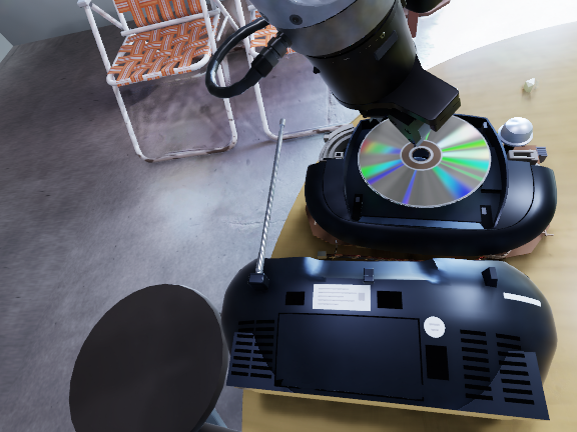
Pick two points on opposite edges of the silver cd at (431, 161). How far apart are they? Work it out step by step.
Actual size ≈ 11.8 cm
Edges: (358, 165), (490, 159)
Size in pixels = √((490 − 358)² + (165 − 159)²) = 132 px
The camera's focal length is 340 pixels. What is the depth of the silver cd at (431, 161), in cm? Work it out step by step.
Distance = focal length × actual size ÷ size in pixels = 340 × 11.8 ÷ 132 = 30.4 cm
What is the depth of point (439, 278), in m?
0.254
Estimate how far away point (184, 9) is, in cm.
153.3
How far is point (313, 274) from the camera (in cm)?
27.8
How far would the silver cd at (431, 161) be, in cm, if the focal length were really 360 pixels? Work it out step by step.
Distance = focal length × actual size ÷ size in pixels = 360 × 11.8 ÷ 132 = 32.2 cm
